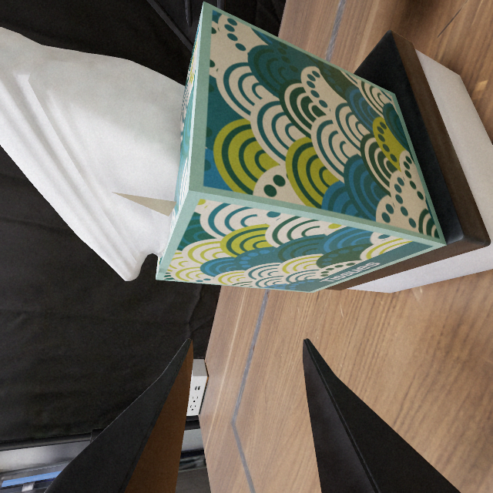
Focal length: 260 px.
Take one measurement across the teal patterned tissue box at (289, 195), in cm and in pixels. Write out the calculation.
Physical span ≈ 14.8 cm
Edge pixels: (246, 287), (349, 72)
Span in the image = √((349 - 246)² + (287 - 72)²) = 238 px
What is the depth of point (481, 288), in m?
0.18
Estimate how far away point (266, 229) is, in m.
0.11
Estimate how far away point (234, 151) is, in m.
0.10
